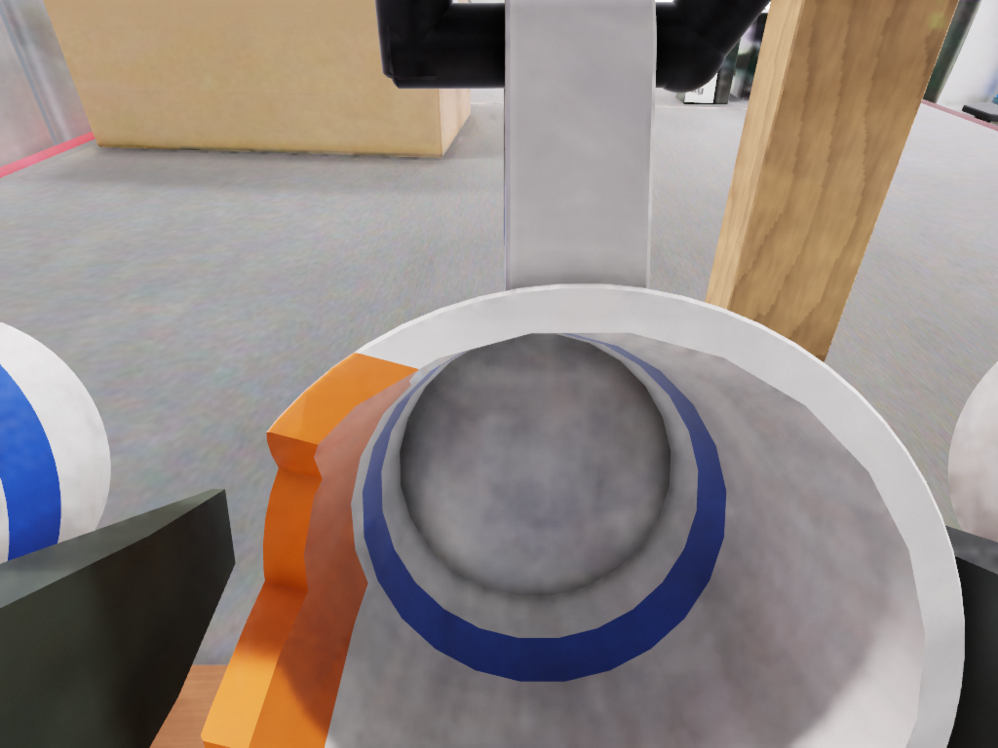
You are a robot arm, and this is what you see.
How far apart sideways are the gripper tips and the spot at 919,350, and in what direction? Answer: 276 mm to the right
How far apart sideways are the gripper tips and the spot at 648,410, and in what direction? Answer: 21 mm to the right
How far apart sideways are the gripper tips and the spot at 381,534, and in what direction? Answer: 19 mm to the left
In the wrist camera's image, what's the vertical gap between the spot at 648,410 and the gripper's pointing direction? Answer: 8 mm up
How much more forward travel do the fingers need to be level with the spot at 919,350? Answer: 317 mm
